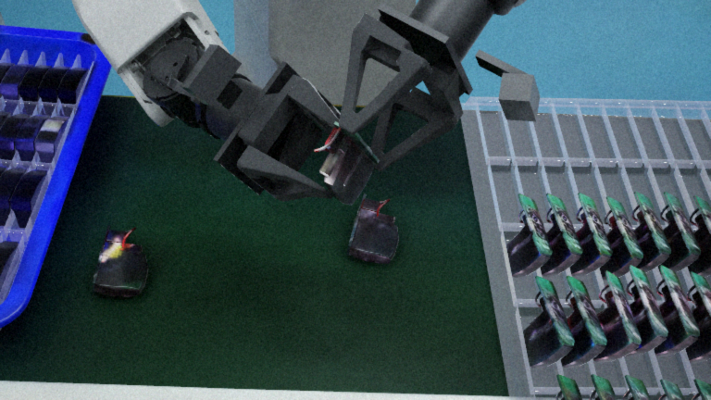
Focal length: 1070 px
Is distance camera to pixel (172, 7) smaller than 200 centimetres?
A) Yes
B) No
A
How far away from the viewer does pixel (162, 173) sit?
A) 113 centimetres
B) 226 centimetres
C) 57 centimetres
A
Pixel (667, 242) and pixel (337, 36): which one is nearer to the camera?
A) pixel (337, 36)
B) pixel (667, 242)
B
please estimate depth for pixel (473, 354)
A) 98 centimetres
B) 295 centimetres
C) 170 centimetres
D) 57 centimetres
A
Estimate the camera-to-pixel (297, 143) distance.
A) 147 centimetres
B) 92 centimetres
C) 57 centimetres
B
